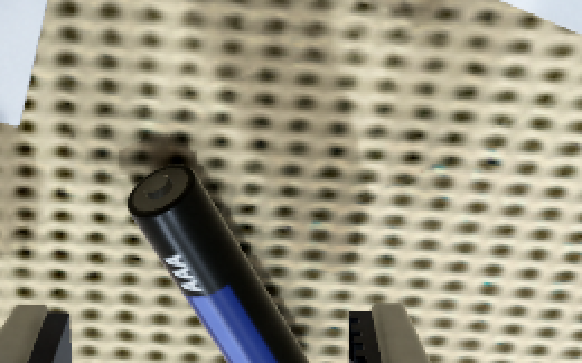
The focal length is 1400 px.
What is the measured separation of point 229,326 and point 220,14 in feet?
0.153

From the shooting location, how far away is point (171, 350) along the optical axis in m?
0.221

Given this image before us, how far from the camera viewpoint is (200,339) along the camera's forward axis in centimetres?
21.9

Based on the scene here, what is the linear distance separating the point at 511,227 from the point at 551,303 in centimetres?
1.7

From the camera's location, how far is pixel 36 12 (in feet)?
0.584

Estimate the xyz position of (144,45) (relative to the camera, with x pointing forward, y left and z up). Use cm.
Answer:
(18.5, 1.9, 1.8)

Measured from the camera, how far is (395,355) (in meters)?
0.171

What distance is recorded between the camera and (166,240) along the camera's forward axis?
0.191 meters

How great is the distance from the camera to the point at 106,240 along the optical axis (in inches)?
8.15

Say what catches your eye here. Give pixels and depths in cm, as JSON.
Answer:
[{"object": "black blue battery", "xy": [227, 276], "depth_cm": 19.7}]

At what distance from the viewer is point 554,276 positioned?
20.8cm

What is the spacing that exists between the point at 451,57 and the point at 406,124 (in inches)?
0.49

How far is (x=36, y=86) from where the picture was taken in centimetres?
19.0

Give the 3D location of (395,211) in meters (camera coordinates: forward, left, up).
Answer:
(0.201, -0.015, -0.004)
